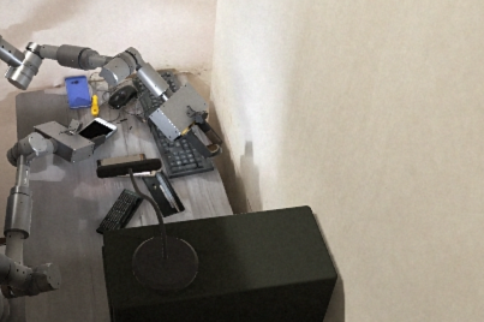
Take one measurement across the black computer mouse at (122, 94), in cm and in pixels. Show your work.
Physical span ≈ 9.6 cm
Endpoints: (111, 106), (133, 85)
Apparent span = √((133 - 111)² + (106 - 85)²) = 30 px
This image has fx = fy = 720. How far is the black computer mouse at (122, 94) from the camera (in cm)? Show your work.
Distance from the camera = focal length · physical span / apparent span = 720 · 9.6 / 30 = 230.4 cm
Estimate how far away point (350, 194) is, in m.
1.268
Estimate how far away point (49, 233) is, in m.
1.841
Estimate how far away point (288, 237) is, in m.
1.407
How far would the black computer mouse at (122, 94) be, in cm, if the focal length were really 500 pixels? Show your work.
Distance from the camera = focal length · physical span / apparent span = 500 · 9.6 / 30 = 160.0 cm
